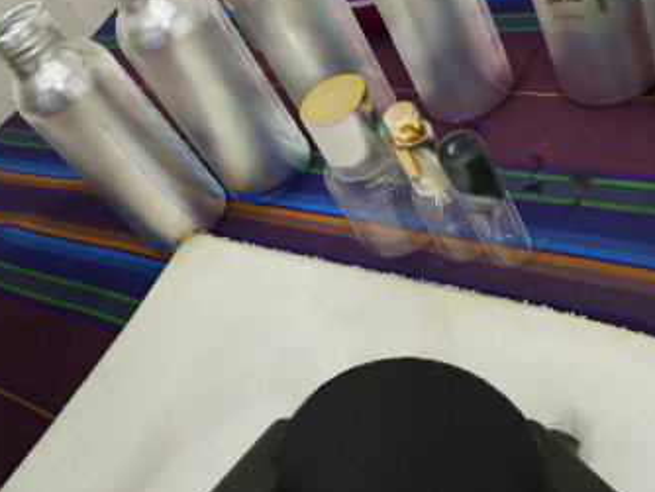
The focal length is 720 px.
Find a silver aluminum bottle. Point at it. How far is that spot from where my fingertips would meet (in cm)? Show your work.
Where the fingertips would meet: at (405, 460), depth ≈ 8.8 cm
Silver aluminum bottle: at (183, 195), depth ≈ 39.9 cm
Ahead = object depth − fingertip depth = 39.9 − 8.8 = 31.1 cm
Right of the fingertips ≈ -11.3 cm
Down from the fingertips ≈ -1.0 cm
Total distance = √(ahead² + right² + down²) = √(31.1² + (-11.3)² + (-1.0)²) = 33.1 cm
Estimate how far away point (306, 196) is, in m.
0.404
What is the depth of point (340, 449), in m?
0.071
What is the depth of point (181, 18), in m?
0.349
